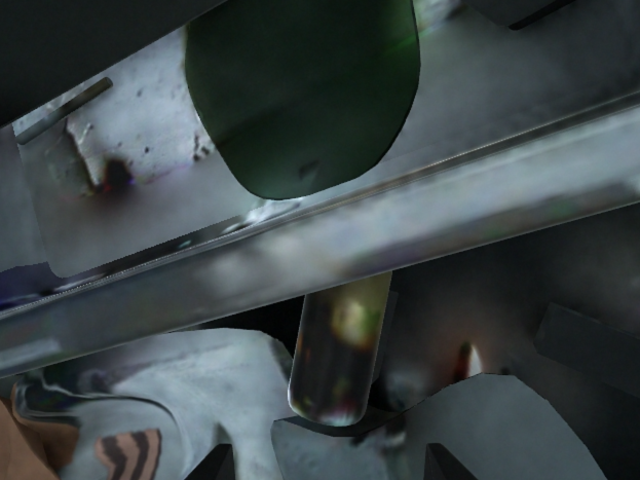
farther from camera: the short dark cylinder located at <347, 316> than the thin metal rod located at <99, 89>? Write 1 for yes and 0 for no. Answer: 0
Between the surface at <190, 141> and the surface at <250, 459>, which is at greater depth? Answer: The surface at <190, 141>.
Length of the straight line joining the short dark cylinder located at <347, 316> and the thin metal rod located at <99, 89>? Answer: 18.8 cm.
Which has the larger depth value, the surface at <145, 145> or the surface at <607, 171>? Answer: The surface at <145, 145>.
